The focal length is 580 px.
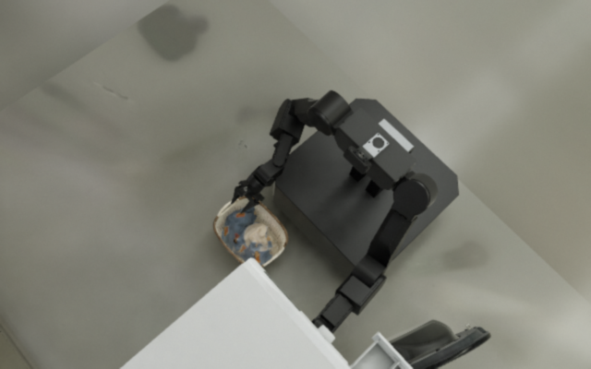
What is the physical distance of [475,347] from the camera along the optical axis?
1.765 m

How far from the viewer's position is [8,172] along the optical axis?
254.4 cm

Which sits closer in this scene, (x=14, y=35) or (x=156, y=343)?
(x=156, y=343)

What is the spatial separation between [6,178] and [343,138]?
155.3 centimetres

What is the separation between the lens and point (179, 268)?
8.066ft

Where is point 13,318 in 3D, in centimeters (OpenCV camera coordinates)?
(-113.5, 54.0, 233.0)

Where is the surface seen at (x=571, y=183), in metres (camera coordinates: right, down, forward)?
(1.316, -0.007, 2.766)

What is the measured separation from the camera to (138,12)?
9.496ft

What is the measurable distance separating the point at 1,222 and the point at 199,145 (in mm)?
900

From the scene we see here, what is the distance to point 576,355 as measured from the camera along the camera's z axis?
8.119 ft

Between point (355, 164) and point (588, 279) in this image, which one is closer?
point (355, 164)

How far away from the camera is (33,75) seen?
2.721 meters

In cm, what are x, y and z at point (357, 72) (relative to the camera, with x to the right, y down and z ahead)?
(31.0, -55.8, 288.2)

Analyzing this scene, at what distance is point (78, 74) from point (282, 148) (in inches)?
46.66

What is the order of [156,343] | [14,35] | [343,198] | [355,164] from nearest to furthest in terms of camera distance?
[156,343] < [355,164] < [343,198] < [14,35]

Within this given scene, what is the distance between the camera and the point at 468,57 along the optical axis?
2.971 metres

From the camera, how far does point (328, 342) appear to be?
1593 mm

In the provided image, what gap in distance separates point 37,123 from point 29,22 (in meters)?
0.554

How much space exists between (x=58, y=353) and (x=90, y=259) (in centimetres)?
39.0

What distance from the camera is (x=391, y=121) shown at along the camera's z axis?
8.253 feet

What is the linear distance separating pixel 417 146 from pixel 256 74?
34.58 inches

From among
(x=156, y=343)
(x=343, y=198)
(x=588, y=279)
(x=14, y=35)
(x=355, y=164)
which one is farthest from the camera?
(x=14, y=35)
